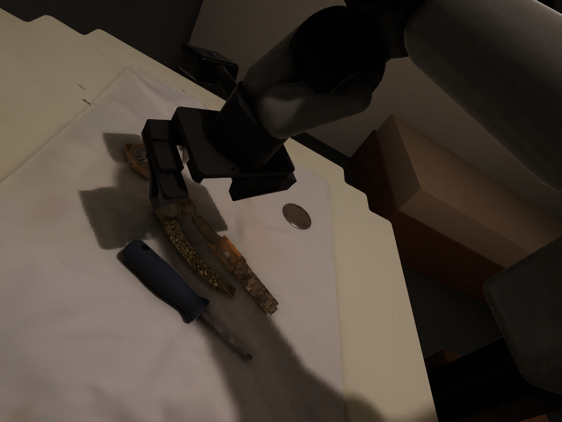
- Assess if the round silver disc at x=294, y=210 is at a larger distance from the camera than the large gold watch at x=256, y=285. (yes/no)
- yes
- Between the spot at pixel x=217, y=328 and the small gold watch at x=167, y=220, how much farther out is the latter?
- 5.9 cm
- Depth to the blue handled screwdriver at x=185, y=298, please.
- 32.1 cm
- Measured from the camera, is the spot at pixel x=169, y=259 farther than the spot at pixel x=520, y=111? (yes/no)
- yes
- Need depth of the spot at pixel x=532, y=105 from the camera.
- 14.8 cm
- i need the depth for the spot at pixel x=524, y=27
- 14.9 cm
- What's the distance to the spot at pixel x=209, y=291 from the camera position?
- 36.2 cm
- From the camera, how far is the spot at pixel x=229, y=243?
- 41.6 cm
